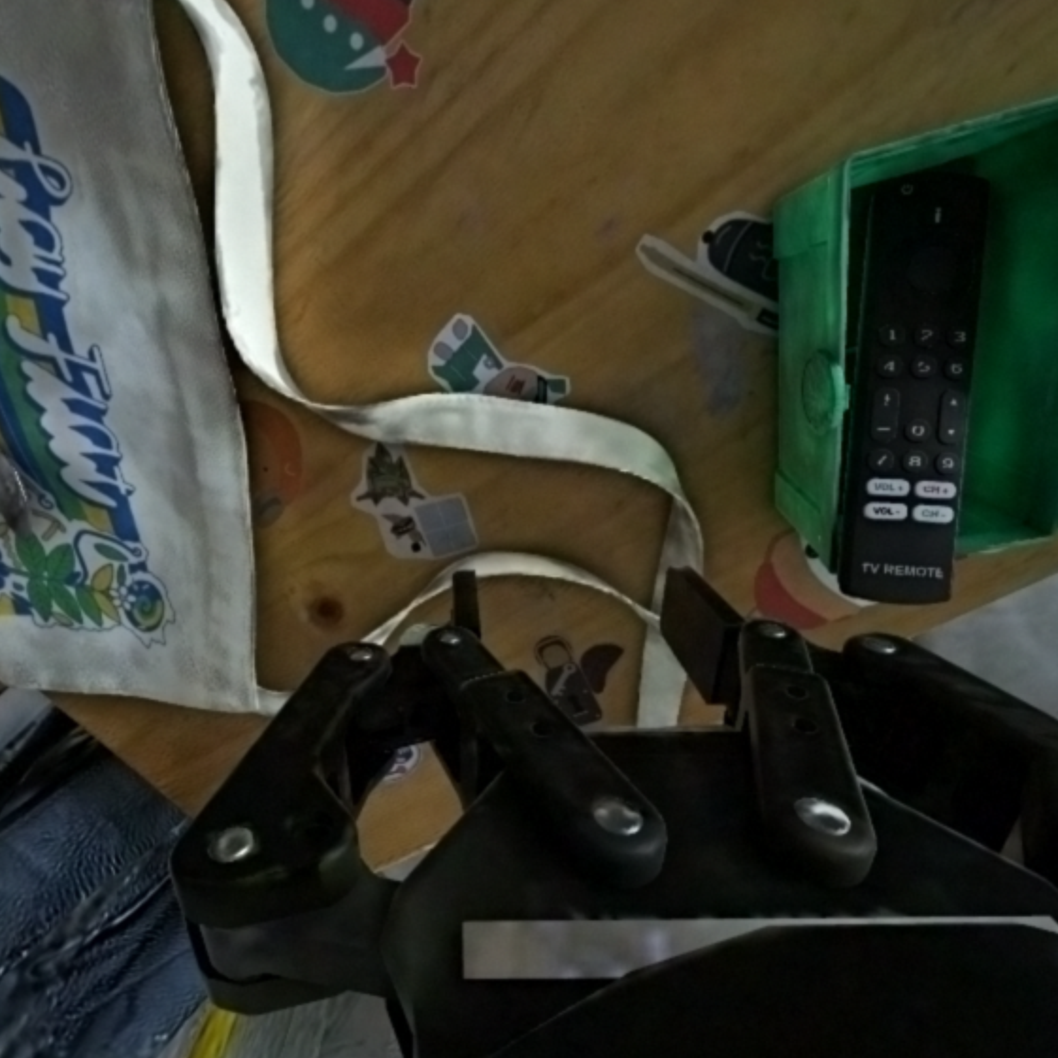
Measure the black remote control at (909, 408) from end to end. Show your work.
Actual size ≈ 15.4 cm
Opposite edges: (892, 603), (932, 171)
Apparent size = √((932 - 892)² + (603 - 171)²) = 434 px
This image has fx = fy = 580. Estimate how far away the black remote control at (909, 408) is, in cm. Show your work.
Depth = focal length · actual size / apparent size = 580 · 15.4 / 434 = 20.6 cm
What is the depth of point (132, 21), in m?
0.203
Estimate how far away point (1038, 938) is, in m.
0.037
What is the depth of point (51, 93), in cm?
22.8
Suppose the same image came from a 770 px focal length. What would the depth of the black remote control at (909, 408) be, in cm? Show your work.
Depth = focal length · actual size / apparent size = 770 · 15.4 / 434 = 27.3 cm
